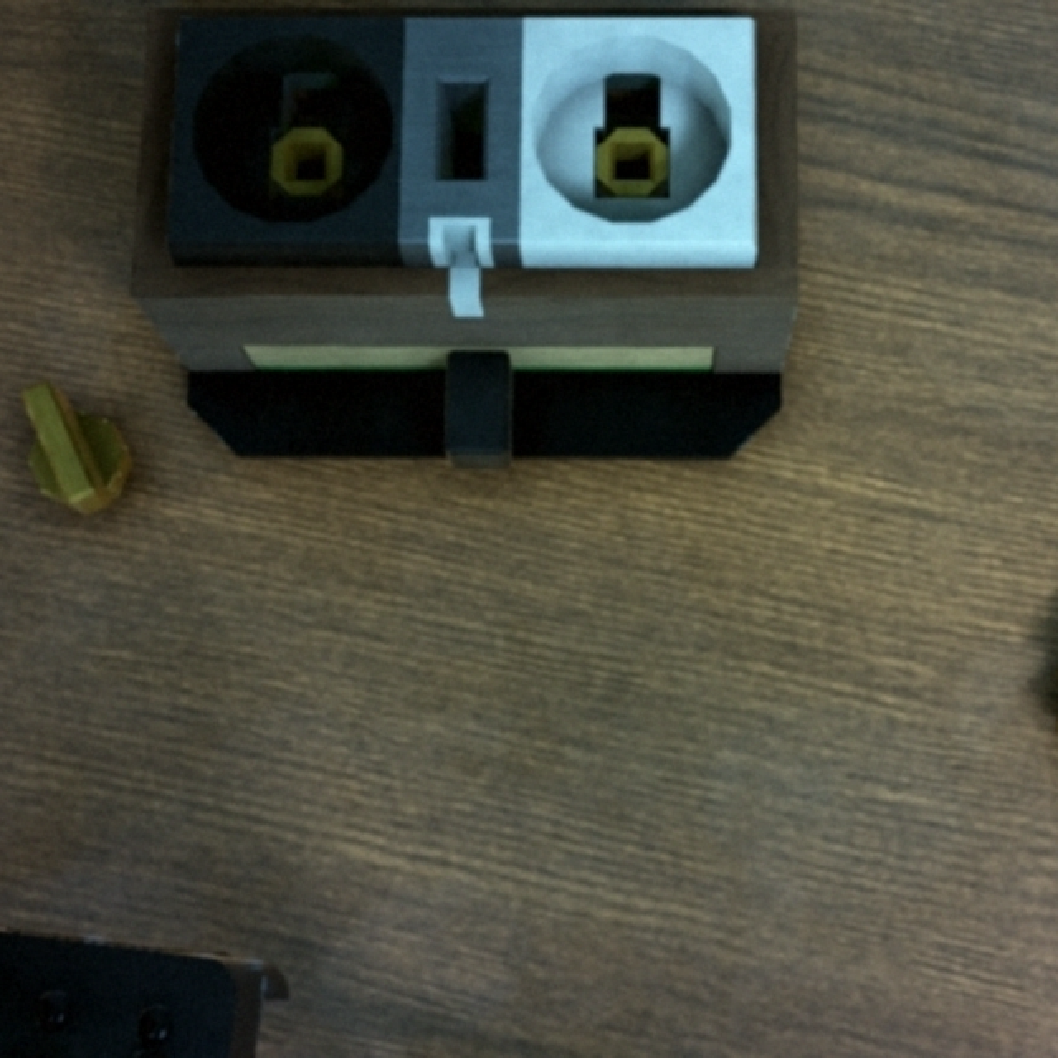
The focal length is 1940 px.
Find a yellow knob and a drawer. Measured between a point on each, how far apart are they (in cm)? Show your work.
Yellow knob: at (81, 445), depth ~ 42.7 cm
Drawer: at (470, 440), depth ~ 42.4 cm
Difference across the image ~ 8.5 cm
Depth difference = 42.7 - 42.4 = 0.3 cm
Straight-line distance = sqrt(difference across the image**2 + depth difference**2) = sqrt(8.5**2 + 0.3**2) = 8.5 cm
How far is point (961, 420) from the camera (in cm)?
44.6
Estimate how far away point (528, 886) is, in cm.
42.5
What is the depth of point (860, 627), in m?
0.436
